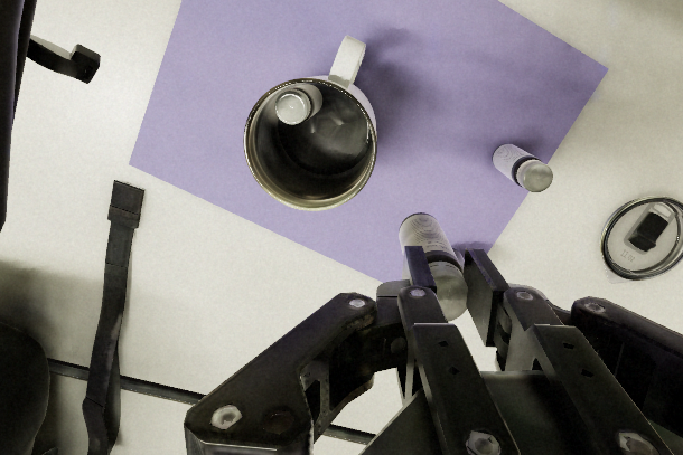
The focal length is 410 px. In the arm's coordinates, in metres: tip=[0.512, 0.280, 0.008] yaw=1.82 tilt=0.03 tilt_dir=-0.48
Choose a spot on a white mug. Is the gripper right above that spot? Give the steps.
White mug: at (303, 171)
Spot straight below the gripper: (440, 265)
Offset right in the image: about -0.086 m
Offset up in the image: about -0.007 m, after correcting for the viewing angle (in raw pixels, the point is above the landing spot)
Image right, in the arm's axes = (cos(yaw), sin(yaw)) = (cos(1.82), sin(1.82)) = (-0.247, 0.969)
Image up, in the arm's axes = (-sin(yaw), cos(yaw)) = (-0.969, -0.247)
Move = offset right * image right + offset up * image up = -0.086 * (-0.247, 0.969) + (-0.007) * (-0.969, -0.247) = (0.028, -0.082) m
Goal = tip + move = (0.512, 0.280) + (0.028, -0.082) = (0.540, 0.198) m
Distance to move = sqrt(0.028^2 + (-0.082)^2) = 0.087 m
Lined up (within 0.02 m)? 0.087 >= 0.02, so no
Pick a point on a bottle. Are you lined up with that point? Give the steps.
Bottle: at (504, 160)
Spot straight below the gripper: (440, 265)
Offset right in the image: about 0.076 m
Offset up in the image: about 0.012 m
Image right, in the arm's axes = (cos(yaw), sin(yaw)) = (cos(1.82), sin(1.82)) = (-0.247, 0.969)
Image up, in the arm's axes = (-sin(yaw), cos(yaw)) = (-0.969, -0.247)
Move = offset right * image right + offset up * image up = 0.076 * (-0.247, 0.969) + 0.012 * (-0.969, -0.247) = (-0.030, 0.071) m
Goal = tip + move = (0.512, 0.280) + (-0.030, 0.071) = (0.482, 0.351) m
Distance to move = sqrt((-0.030)^2 + 0.071^2) = 0.077 m
Lined up (within 0.02 m)? 0.077 >= 0.02, so no
